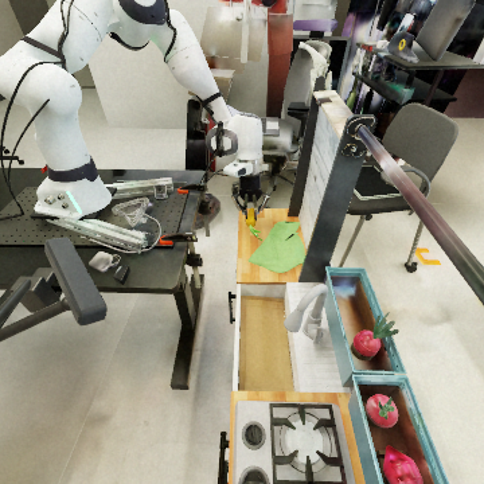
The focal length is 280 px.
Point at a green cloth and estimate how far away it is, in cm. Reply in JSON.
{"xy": [287, 245], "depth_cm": 99.5}
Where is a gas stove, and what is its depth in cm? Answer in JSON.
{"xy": [315, 456], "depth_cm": 54.6}
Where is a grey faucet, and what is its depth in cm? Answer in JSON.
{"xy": [292, 320], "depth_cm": 61.3}
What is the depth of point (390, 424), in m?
0.47
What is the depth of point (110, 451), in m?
1.04
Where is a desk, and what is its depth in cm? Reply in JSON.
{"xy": [451, 62], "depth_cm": 144.7}
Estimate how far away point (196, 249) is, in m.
1.82
